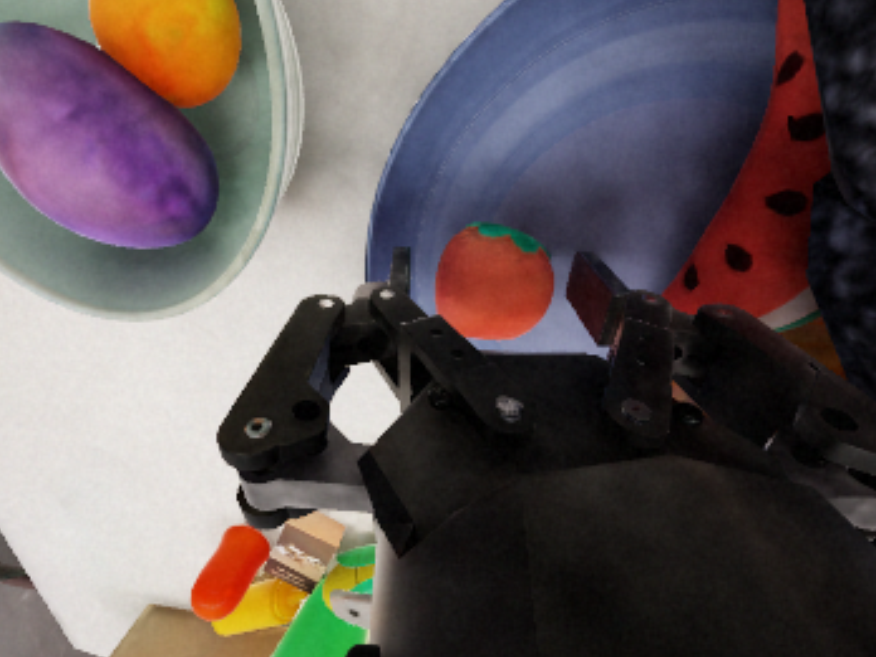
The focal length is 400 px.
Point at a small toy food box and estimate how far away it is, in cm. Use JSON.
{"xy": [318, 534], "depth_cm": 30.4}
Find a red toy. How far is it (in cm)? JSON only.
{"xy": [232, 550], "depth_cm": 33.0}
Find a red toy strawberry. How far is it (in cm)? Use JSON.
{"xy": [474, 273], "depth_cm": 15.2}
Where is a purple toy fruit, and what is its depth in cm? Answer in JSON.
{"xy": [132, 172], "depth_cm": 14.0}
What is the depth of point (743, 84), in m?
0.15
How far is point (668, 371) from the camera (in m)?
0.09
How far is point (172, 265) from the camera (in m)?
0.18
